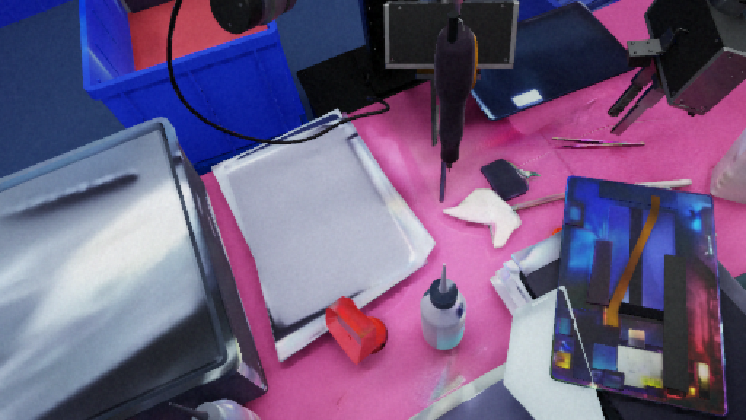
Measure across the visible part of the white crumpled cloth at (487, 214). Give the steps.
Physical span ≈ 7.8 cm
Endpoints: (464, 199), (512, 231)
Apparent span = √((512 - 464)² + (231 - 199)²) = 58 px
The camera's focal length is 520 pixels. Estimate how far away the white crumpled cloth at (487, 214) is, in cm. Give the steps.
Distance = focal length · physical span / apparent span = 520 · 7.8 / 58 = 69.9 cm
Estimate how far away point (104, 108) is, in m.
1.94
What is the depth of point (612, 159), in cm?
72.2
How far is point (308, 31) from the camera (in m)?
2.03
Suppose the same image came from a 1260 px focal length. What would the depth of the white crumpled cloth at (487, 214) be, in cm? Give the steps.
Distance = focal length · physical span / apparent span = 1260 · 7.8 / 58 = 169.4 cm
